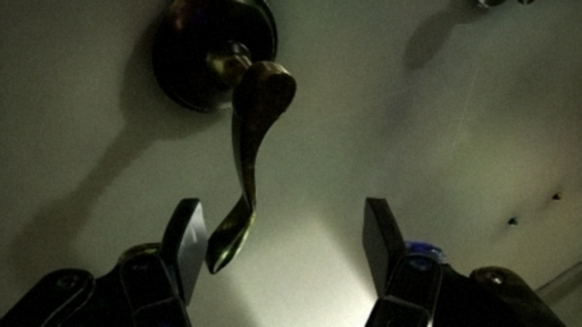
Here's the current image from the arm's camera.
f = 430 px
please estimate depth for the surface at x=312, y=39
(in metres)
I'd say 0.241 metres.

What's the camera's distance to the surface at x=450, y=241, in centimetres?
Maybe 54.6 centimetres.

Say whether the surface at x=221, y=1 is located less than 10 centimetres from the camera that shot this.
no

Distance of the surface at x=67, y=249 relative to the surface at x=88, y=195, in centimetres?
It's about 4.1 centimetres.

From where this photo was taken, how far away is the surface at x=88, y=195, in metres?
0.233 metres.

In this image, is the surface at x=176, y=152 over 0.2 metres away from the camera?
yes

